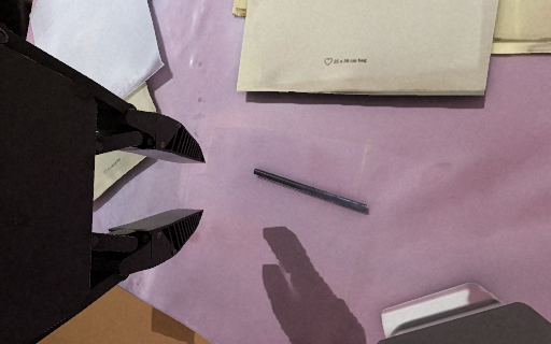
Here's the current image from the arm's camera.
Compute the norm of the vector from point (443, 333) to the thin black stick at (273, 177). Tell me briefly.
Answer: My estimate is 20.1 cm.
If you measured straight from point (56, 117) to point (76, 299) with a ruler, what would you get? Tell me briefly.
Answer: 5.8 cm
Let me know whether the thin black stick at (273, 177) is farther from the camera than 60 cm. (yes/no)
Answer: no
